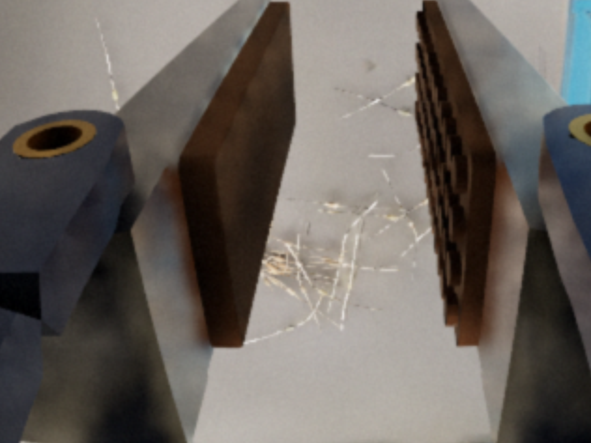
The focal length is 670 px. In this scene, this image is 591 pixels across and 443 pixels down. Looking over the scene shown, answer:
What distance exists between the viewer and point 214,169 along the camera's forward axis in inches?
2.06

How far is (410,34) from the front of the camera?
223 mm

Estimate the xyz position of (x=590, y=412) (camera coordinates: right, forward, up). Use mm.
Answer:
(22, 46, -15)

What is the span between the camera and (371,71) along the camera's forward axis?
0.23 m

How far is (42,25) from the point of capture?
0.23m

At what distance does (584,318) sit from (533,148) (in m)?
0.02

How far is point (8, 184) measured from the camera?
1.51 inches

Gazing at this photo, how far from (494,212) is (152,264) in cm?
2.6

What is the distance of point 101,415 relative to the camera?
0.167ft

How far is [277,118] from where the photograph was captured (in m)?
0.09

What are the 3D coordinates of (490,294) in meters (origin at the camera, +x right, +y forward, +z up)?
(0.016, 0.053, -0.006)

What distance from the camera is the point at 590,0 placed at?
21.0cm

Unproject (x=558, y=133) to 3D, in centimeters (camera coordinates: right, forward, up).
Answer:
(1.7, 4.0, 0.5)

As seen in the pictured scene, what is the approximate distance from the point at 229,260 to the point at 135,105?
0.02 metres

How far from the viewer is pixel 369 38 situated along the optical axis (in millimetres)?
225
